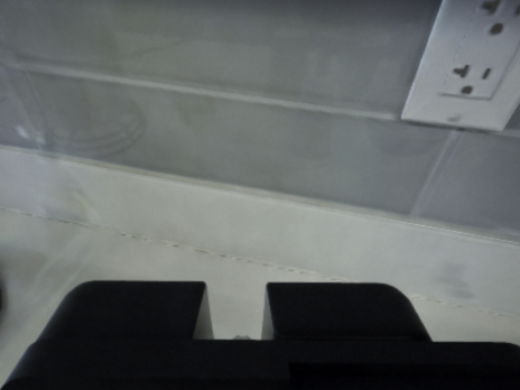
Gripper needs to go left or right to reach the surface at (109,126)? left
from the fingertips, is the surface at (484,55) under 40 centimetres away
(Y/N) Y
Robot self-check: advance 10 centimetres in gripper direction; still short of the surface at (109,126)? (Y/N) Y
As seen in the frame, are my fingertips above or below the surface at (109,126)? below
